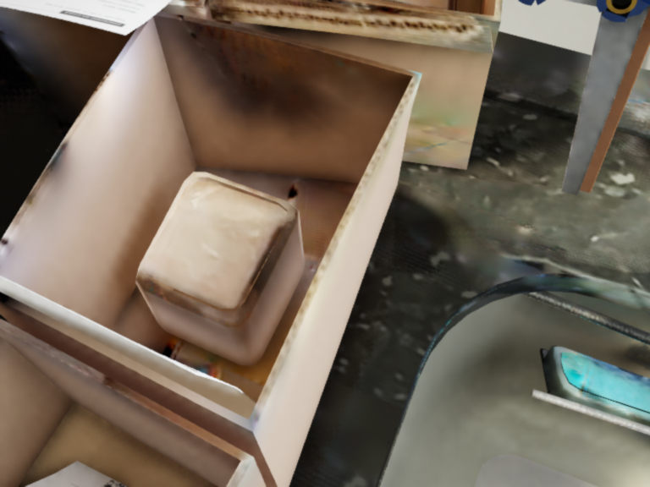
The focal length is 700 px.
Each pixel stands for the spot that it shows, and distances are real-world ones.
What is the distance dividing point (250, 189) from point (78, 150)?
0.084m

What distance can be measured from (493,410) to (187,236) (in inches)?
11.48

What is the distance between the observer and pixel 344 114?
0.353 metres

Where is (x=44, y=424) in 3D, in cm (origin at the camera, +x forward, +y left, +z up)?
(33.9, 13.6, -8.7)

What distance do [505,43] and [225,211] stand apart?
0.238m

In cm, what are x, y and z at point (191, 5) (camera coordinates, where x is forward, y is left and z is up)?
(33.9, 6.4, 11.5)

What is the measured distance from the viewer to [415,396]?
0.444 m

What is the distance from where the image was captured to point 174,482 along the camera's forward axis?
0.338 metres

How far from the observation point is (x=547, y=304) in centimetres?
43.3

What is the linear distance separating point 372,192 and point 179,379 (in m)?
0.114

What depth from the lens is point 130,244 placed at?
1.222 feet

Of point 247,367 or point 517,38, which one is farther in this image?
point 517,38

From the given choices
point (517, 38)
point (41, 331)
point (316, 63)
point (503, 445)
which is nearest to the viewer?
point (41, 331)

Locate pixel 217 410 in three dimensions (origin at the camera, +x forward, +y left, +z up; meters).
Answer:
(0.241, 0.037, -0.057)

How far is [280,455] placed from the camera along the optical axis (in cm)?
29.5

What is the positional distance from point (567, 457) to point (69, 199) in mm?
391

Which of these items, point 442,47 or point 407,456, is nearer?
point 442,47

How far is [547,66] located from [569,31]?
4.443 ft

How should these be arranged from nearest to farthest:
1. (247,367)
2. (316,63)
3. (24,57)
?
(316,63) → (247,367) → (24,57)

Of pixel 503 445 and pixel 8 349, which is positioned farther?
pixel 503 445

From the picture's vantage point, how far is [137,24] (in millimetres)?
310

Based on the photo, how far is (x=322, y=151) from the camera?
1.288 feet

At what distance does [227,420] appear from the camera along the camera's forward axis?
0.792 feet
